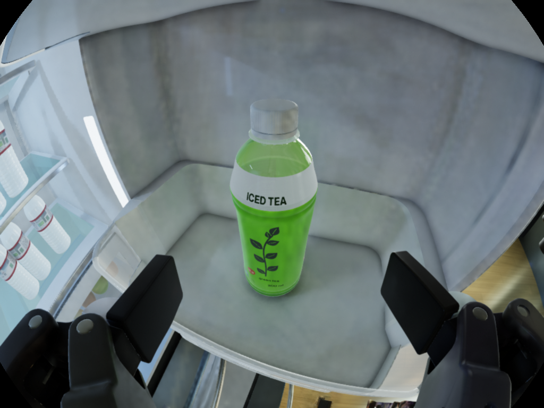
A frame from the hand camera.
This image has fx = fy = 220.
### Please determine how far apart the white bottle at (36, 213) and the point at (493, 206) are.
Approx. 730 mm

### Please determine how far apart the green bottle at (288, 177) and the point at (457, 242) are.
Approx. 161 mm

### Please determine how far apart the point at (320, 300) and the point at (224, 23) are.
Approx. 315 mm

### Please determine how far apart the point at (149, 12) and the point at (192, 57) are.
Approx. 76 mm

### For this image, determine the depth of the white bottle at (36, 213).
Approx. 286 mm

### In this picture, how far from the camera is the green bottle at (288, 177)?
Approx. 128 mm

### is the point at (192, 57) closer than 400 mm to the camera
Yes

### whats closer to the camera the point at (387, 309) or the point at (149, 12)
The point at (149, 12)

